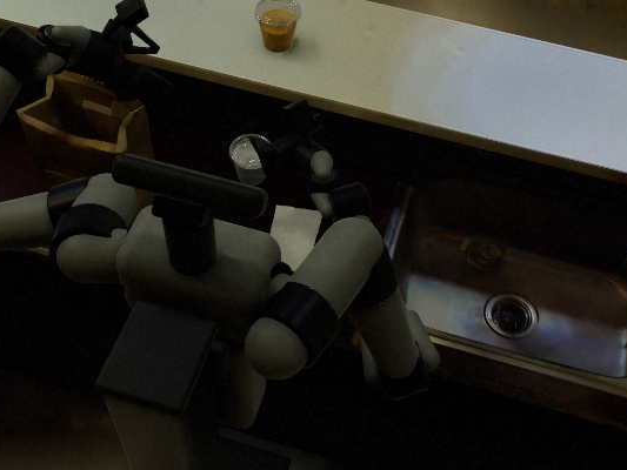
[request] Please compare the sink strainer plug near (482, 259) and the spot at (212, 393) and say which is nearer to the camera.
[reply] the spot at (212, 393)
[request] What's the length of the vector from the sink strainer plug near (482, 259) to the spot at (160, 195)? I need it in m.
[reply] 1.07 m
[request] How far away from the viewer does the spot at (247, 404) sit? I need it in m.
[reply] 1.27 m
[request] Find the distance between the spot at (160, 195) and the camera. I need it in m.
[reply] 0.93 m
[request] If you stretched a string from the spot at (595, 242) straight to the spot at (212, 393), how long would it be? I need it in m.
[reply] 1.00 m
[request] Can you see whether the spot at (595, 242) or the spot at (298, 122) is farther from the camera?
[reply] the spot at (595, 242)
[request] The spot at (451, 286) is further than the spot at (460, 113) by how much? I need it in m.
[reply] 0.27 m
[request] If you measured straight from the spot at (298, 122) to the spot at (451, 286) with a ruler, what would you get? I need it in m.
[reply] 0.59 m
